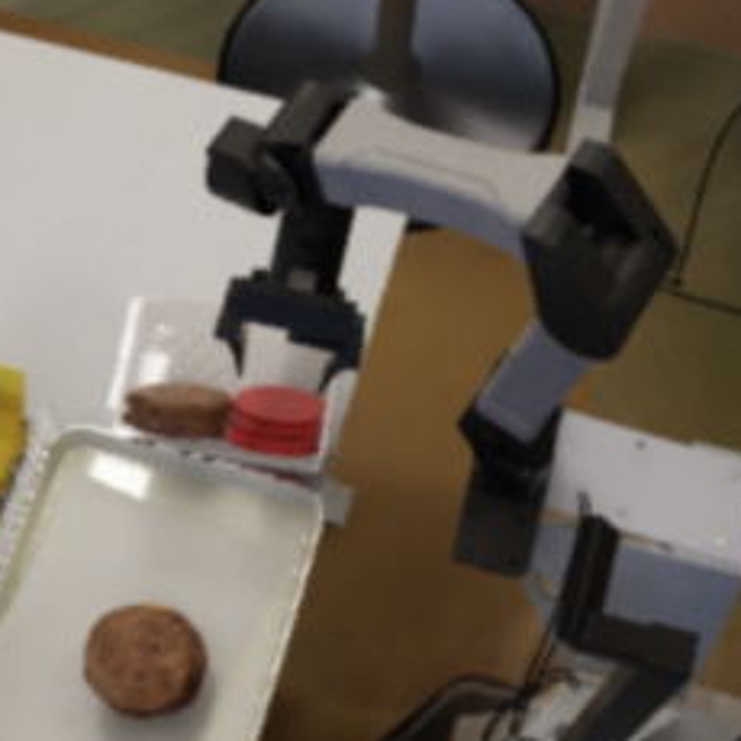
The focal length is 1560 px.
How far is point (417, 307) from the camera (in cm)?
240.7
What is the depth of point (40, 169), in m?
1.527
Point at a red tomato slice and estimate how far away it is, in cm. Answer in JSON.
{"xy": [294, 401], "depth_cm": 140.3}
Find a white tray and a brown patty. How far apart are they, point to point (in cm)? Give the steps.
White tray: pixel (252, 674), depth ≈ 133.3 cm
Brown patty: pixel (143, 649), depth ≈ 127.2 cm
Difference across the image ≈ 9.3 cm
Depth difference = 133.3 − 127.2 = 6.1 cm
Distance = √(difference across the image² + depth difference²) = √(9.3² + 6.1²) = 11.1 cm
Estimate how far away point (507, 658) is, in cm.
219.4
